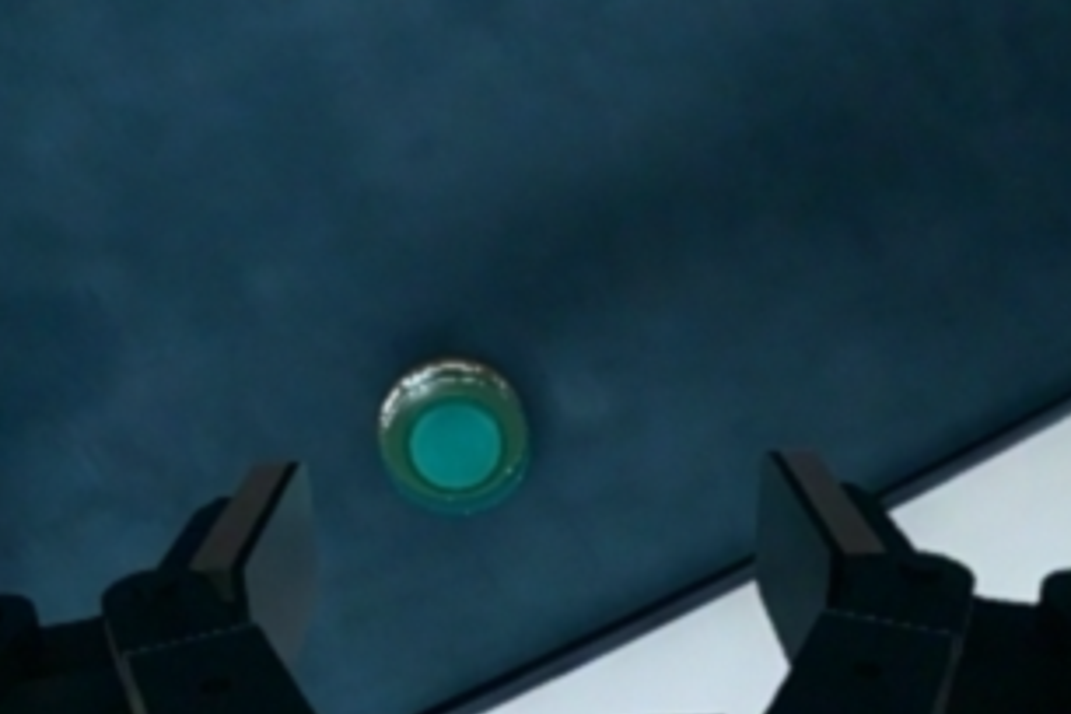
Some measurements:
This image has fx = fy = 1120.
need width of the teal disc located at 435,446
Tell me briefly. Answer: Around 30mm, I'd say.
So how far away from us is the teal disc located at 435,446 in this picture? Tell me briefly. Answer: The depth is 225mm.
